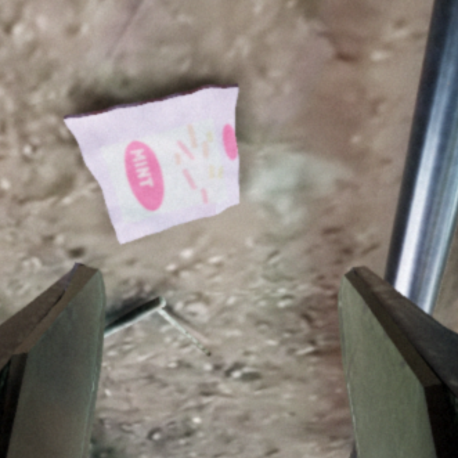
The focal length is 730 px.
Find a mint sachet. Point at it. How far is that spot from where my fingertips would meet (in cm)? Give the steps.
Where the fingertips would meet: pixel (216, 262), depth ≈ 14.2 cm
Mint sachet: pixel (168, 140), depth ≈ 22.5 cm
Ahead = object depth − fingertip depth = 22.5 − 14.2 = 8.3 cm
Right of the fingertips ≈ -1.2 cm
Down from the fingertips ≈ -3.4 cm
Distance = √(ahead² + right² + down²) = √(8.3² + (-1.2)² + (-3.4)²) = 9.0 cm
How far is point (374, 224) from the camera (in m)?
0.252
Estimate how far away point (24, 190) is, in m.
0.241
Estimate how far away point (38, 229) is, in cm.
25.1
